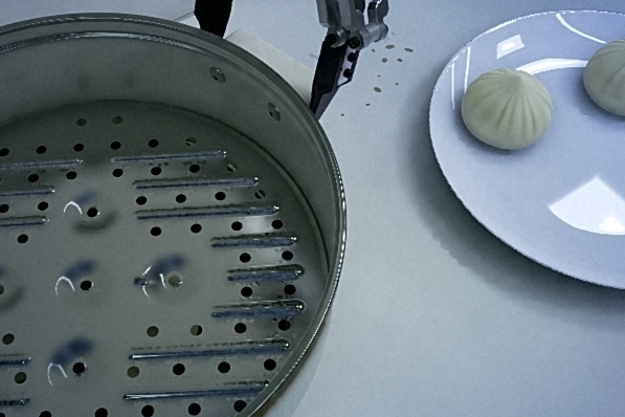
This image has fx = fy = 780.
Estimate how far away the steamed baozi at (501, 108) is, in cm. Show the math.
Actual span: about 7.6 cm
Endpoints: (461, 108), (552, 108)
Span in pixels = 552 - 461 = 91 px
Depth = focal length * actual span / span in pixels = 780 * 7.6 / 91 = 65.1 cm
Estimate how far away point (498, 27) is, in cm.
74.7
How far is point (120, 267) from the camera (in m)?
0.46
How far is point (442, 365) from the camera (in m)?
0.59
